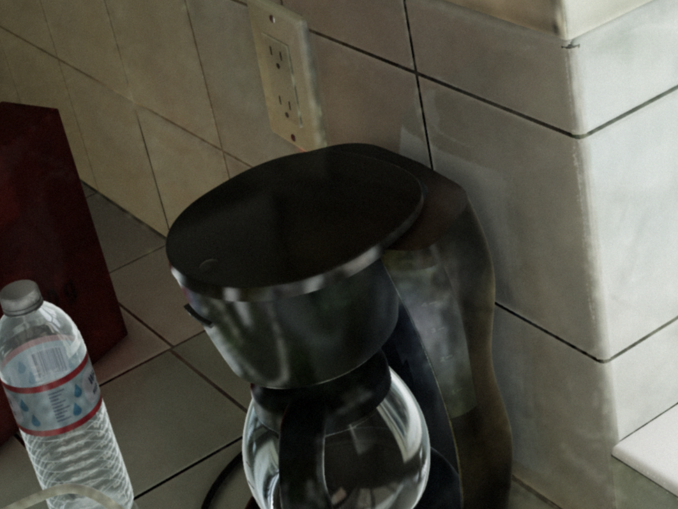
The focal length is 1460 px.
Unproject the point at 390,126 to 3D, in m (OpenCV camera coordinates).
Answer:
(0.034, -0.084, 0.956)

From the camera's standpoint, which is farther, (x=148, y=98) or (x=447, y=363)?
(x=148, y=98)

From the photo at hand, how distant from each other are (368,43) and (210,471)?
1.178ft

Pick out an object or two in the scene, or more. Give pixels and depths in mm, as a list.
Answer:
- glass coffee pot [314, 481]: 853 mm
- beige power cord [38, 497]: 1033 mm

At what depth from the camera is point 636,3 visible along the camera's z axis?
0.788m

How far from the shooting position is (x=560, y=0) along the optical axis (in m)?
0.758

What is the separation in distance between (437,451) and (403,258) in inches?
10.14

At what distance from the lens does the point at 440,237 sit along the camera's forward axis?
842mm

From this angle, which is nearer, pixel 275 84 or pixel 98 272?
pixel 275 84

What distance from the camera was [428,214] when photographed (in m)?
0.866

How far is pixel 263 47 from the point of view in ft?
3.434

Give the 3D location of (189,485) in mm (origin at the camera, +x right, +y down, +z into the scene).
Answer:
(-112, 172, 1087)

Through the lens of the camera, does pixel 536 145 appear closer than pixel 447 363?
Yes

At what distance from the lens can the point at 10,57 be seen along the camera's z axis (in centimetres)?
157.9

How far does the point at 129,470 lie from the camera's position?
1.116 m

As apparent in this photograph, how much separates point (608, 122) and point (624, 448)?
0.217m

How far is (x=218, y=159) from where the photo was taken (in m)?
1.222

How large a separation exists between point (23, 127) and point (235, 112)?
0.166 metres
